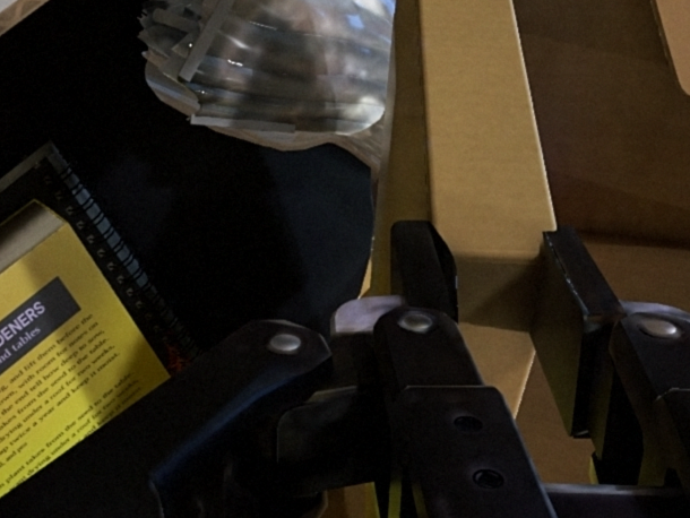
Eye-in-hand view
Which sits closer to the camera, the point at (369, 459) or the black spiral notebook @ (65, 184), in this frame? The point at (369, 459).
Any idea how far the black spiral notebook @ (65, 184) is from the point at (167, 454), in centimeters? 27.5 centimeters.
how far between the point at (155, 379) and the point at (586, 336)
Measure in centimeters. 27.3 centimeters.
